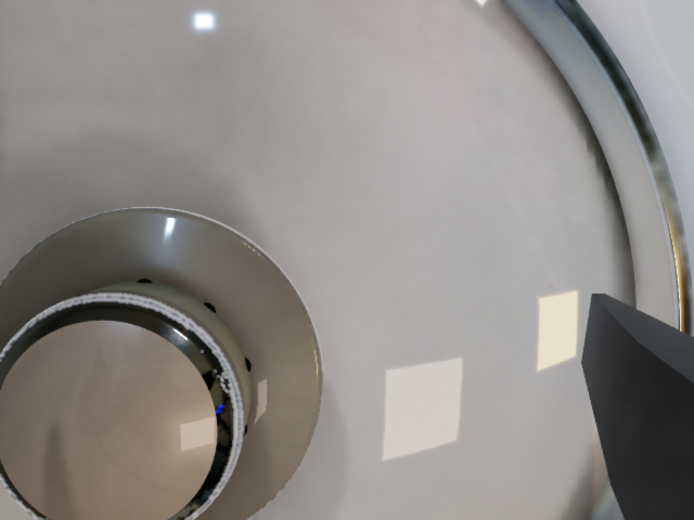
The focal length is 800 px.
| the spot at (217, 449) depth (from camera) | 13.3 centimetres |
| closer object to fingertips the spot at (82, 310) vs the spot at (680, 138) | the spot at (82, 310) |
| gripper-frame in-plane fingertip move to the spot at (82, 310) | left 3.2 centimetres / down 1.4 centimetres |
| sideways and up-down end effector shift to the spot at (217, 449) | left 1.1 centimetres / down 3.5 centimetres |
